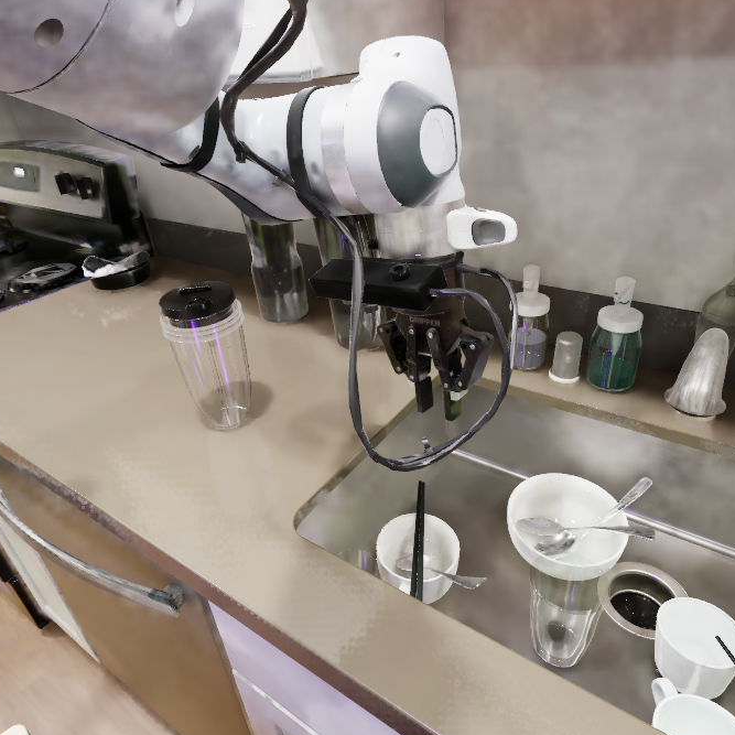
**Quick one: depth of the clear glass near (x=555, y=603)? (in cm) Number only.**
67.1

**How much farther from the viewer is the spot at pixel (x=287, y=89) than the white mug near (x=713, y=671)? (in cm) Number only.**
44.1

**How far do you reckon the clear glass near (x=555, y=603) is from the soap dispenser near (x=618, y=358)? (in cm) Number only.**
34.0

**Distance from camera to the tap lever near (x=726, y=306) minus distance to the spot at pixel (x=97, y=57): what is it? (in cm) Number only.**
44.9

**is the clear jar near (x=216, y=384) behind the spot at pixel (x=9, y=125) depth-wise**
nope

**How much distance separates the camera from the soap dispenser near (x=618, y=358)? (in cm) Number only.**
74.6

**What's the camera's distance to the spot at pixel (x=660, y=332)? (in cm) Number only.**
79.6

